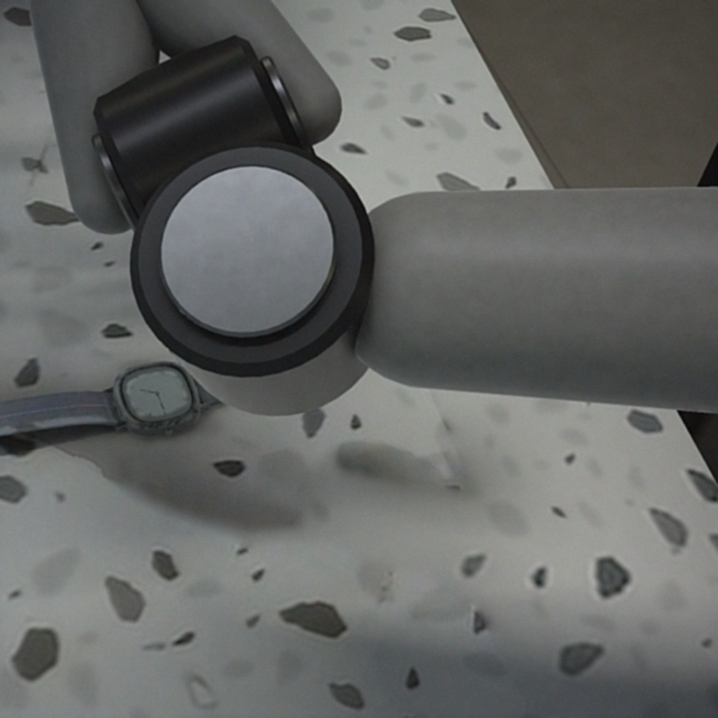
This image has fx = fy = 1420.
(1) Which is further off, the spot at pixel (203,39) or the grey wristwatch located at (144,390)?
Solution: The grey wristwatch located at (144,390)
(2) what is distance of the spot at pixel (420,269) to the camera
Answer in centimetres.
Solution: Approximately 36.0 cm
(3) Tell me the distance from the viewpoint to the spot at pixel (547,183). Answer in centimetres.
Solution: Approximately 70.0 cm
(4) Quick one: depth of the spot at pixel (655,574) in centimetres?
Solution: Approximately 56.4 cm
